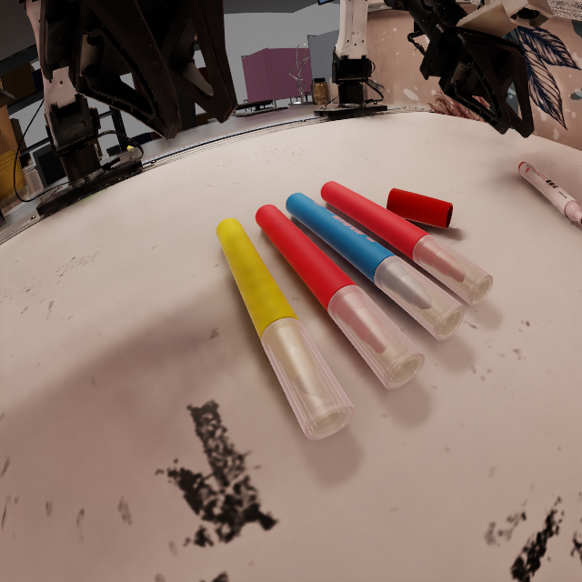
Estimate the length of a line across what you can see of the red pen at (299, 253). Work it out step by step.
Physical size ~ 1.4 cm
Edges: (289, 263), (313, 242)
Apparent size = sqrt((313 - 289)**2 + (263 - 242)**2) = 32 px
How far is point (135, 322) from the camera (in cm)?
12.8
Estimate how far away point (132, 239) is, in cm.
20.7
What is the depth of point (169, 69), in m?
0.13
